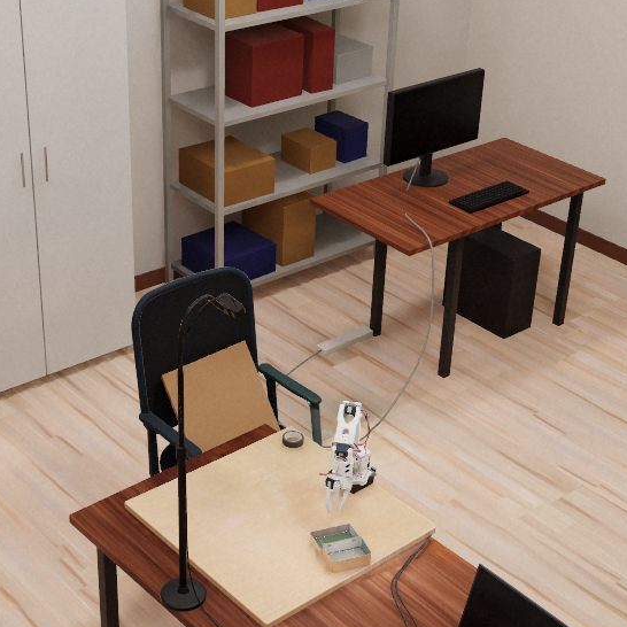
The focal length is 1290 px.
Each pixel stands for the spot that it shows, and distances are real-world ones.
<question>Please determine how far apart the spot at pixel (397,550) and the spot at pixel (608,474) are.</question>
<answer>Approximately 187 cm.</answer>
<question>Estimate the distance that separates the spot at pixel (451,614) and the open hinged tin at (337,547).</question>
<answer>I'd say 35 cm.</answer>
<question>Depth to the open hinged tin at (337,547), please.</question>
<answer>Looks like 336 cm.</answer>
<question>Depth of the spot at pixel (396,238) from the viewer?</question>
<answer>Somewhere near 507 cm.</answer>
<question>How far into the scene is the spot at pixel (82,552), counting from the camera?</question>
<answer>Looks like 450 cm.</answer>
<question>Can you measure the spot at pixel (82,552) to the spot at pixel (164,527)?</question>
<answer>My estimate is 118 cm.</answer>
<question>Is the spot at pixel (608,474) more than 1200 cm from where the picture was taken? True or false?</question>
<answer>False</answer>
